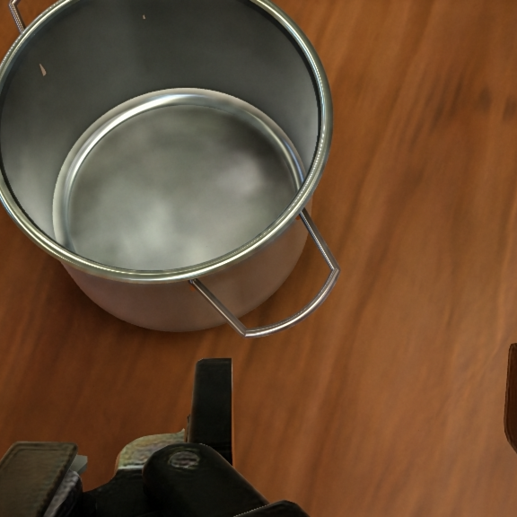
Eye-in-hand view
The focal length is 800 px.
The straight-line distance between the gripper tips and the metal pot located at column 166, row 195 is 135 millimeters.
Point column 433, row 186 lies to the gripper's right.
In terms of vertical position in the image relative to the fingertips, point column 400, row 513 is further down.
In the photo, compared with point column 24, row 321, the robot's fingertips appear lower.
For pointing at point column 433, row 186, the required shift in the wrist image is up.
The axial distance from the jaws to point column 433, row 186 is 122 millimeters.
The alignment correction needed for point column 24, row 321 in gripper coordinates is 97 millimeters to the left and 25 millimeters down.
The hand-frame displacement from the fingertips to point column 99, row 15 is 66 millimeters to the left, 75 millimeters up and 101 millimeters forward.
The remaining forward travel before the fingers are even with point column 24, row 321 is 102 millimeters.
